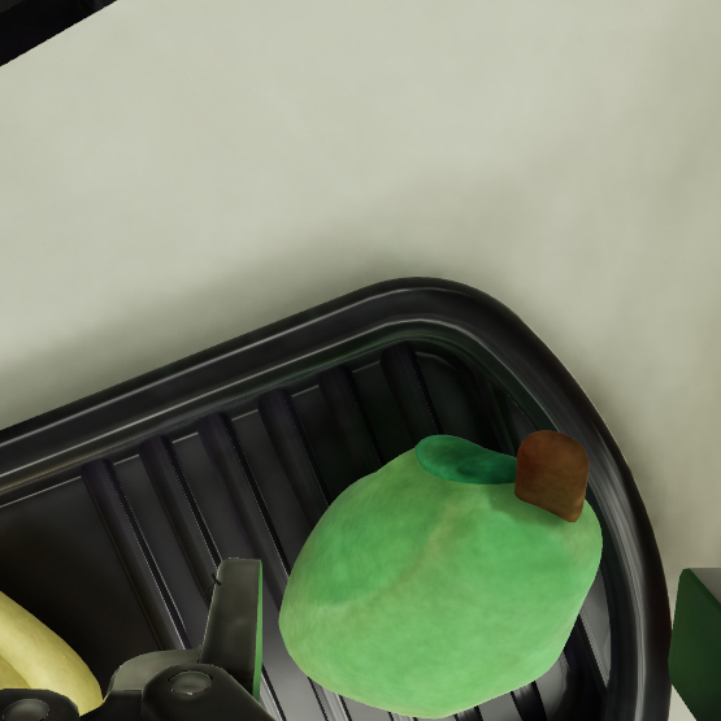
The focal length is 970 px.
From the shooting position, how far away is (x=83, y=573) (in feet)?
0.864

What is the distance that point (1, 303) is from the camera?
25.6 centimetres

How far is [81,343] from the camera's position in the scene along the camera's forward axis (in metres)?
0.257

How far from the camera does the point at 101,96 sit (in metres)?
0.249

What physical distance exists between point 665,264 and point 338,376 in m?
0.089

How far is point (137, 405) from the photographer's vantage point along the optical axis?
0.229 metres

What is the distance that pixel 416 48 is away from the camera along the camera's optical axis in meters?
0.249

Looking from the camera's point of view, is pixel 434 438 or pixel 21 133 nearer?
pixel 434 438

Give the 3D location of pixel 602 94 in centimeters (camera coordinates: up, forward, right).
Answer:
(6.6, 25.1, 6.0)

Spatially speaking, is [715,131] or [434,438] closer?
[434,438]

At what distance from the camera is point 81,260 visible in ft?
0.835

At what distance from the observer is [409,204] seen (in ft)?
0.833

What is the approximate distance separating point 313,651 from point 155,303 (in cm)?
10.2

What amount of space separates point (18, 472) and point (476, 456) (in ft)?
0.366

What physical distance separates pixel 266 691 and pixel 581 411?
0.389 feet

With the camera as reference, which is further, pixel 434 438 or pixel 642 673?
pixel 642 673

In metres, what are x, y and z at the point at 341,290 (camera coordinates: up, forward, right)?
(0.018, 0.257, -0.005)

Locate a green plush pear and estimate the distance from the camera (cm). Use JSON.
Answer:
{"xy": [424, 576], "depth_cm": 18.8}
